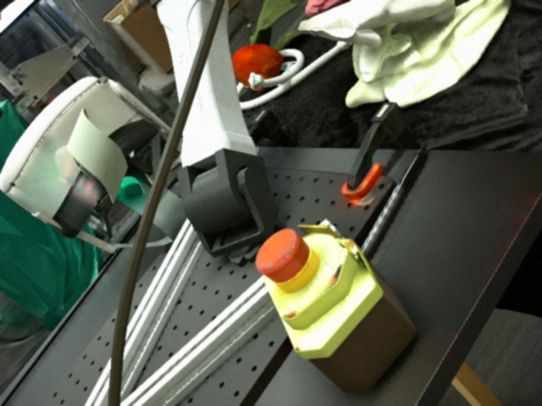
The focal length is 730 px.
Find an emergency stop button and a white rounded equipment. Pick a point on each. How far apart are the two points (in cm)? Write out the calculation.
Emergency stop button: at (318, 270), depth ≈ 53.7 cm
White rounded equipment: at (91, 112), depth ≈ 80.6 cm
Gap in the image plane ≈ 27.5 cm
Depth gap = 80.6 − 53.7 = 26.9 cm
Straight-line distance = √(gap in the image plane² + depth gap²) = √(27.5² + 26.9²) = 38.5 cm
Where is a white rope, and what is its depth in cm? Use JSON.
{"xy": [290, 78], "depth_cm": 116.4}
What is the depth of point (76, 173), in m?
0.80
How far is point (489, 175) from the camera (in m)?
0.61
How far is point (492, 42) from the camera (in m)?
0.88
